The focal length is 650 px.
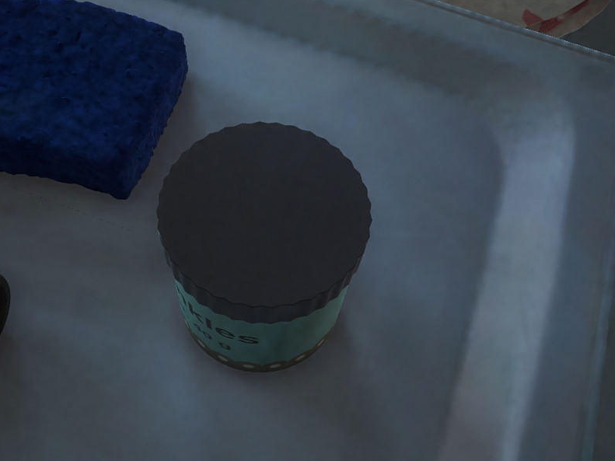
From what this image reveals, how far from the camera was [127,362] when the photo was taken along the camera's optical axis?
181 millimetres

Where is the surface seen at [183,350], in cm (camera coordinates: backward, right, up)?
(-18.4, -3.5, -3.4)

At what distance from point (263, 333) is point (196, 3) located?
0.492ft

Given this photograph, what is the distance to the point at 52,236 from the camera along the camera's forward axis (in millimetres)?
198

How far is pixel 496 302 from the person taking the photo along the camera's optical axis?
0.198m

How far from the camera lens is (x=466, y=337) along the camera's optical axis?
0.195 meters

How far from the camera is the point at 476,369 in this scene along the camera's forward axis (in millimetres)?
188

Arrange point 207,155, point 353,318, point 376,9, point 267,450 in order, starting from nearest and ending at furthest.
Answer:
point 207,155
point 267,450
point 353,318
point 376,9

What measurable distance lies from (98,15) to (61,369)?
0.382 ft

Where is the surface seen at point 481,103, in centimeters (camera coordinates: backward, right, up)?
(-23.9, 6.3, 4.6)

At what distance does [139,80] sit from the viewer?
0.205 metres

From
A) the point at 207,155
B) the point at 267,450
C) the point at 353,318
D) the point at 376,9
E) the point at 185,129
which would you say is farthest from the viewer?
the point at 376,9

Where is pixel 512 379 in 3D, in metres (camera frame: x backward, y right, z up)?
(-0.183, 0.057, -0.042)

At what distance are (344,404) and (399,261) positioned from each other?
4.9 cm

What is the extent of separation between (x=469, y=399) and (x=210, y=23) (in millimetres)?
161

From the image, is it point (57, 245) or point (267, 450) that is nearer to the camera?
point (267, 450)

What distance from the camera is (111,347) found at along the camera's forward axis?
183mm

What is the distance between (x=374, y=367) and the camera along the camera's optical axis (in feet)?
0.616

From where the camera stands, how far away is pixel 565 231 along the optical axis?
207 mm

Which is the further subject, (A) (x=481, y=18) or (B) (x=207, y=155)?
(A) (x=481, y=18)

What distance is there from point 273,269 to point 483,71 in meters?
0.140

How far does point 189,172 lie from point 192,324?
0.143 ft

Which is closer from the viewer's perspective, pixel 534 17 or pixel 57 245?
pixel 57 245
